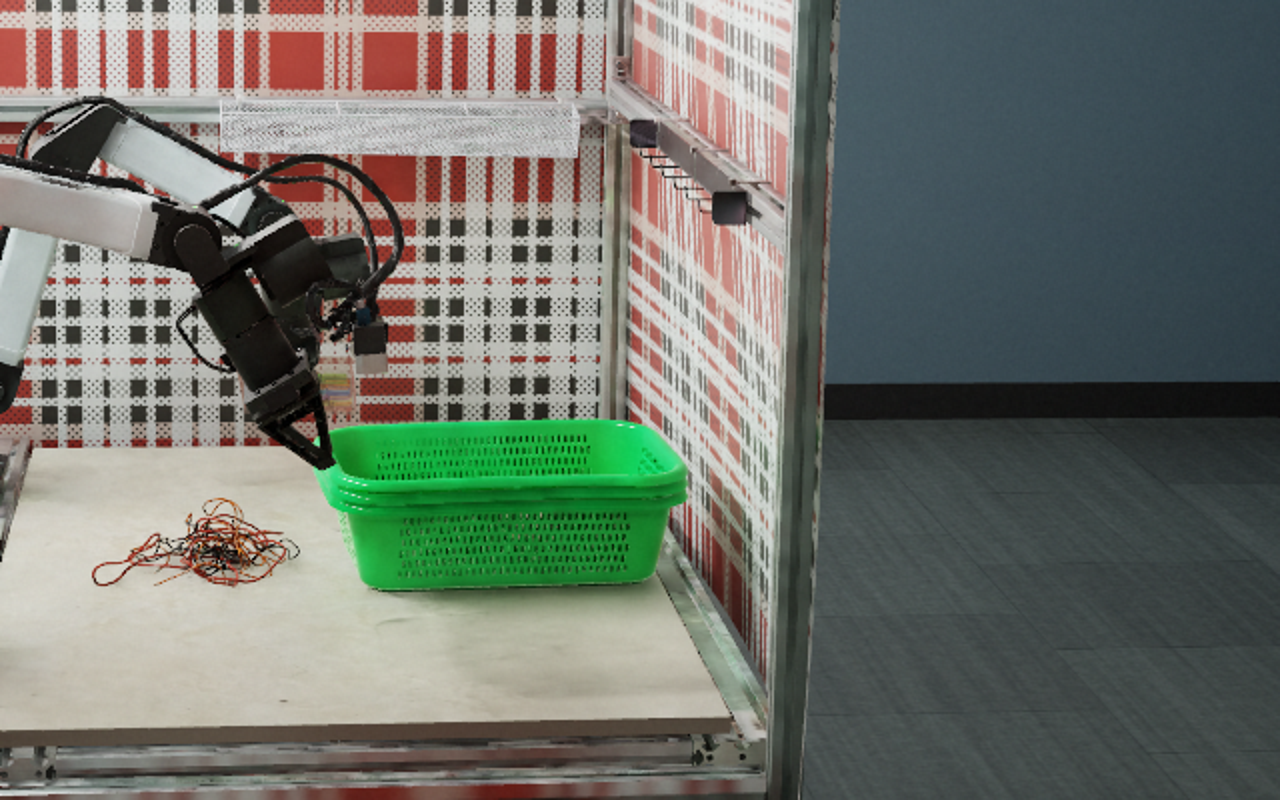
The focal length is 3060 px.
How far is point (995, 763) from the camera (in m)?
5.033
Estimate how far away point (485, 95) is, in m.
3.818
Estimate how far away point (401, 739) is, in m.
2.750
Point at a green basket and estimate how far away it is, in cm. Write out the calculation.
Position in the image: (375, 547)
Edges: (340, 529), (661, 548)
Apparent span = sqrt((661 - 340)^2 + (548 - 529)^2) = 322 px
Real span ≈ 33.5 cm
Depth = focal length * real span / apparent span = 3060 * 33.5 / 322 = 318.4 cm
